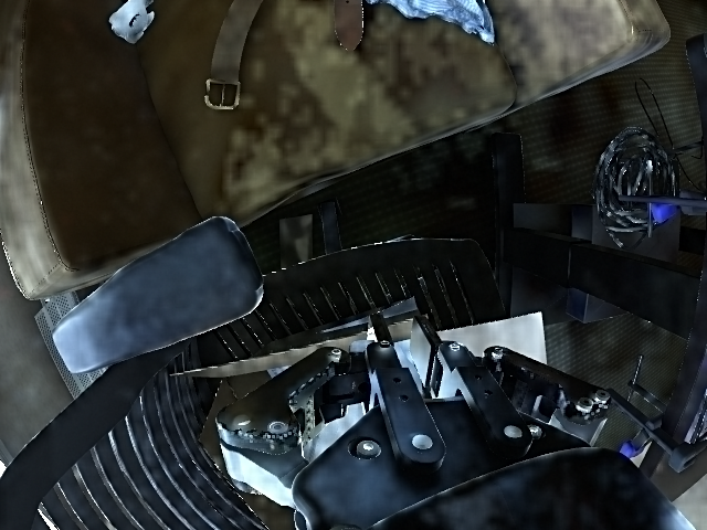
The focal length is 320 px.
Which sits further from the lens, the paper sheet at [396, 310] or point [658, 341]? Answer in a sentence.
Of point [658, 341] and the paper sheet at [396, 310], the camera is farther from point [658, 341].

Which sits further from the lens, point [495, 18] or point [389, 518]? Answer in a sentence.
Of point [389, 518] and point [495, 18], the camera is farther from point [495, 18].

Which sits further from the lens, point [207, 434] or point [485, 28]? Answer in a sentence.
Of point [485, 28] and point [207, 434], the camera is farther from point [485, 28].

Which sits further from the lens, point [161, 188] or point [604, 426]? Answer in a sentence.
Of point [604, 426] and point [161, 188], the camera is farther from point [604, 426].

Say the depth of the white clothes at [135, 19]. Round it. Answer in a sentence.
The photo places the white clothes at [135, 19] at a depth of 34 cm.

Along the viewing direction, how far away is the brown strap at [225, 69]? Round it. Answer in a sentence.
The z-distance from the camera to the brown strap at [225, 69] is 35 cm.

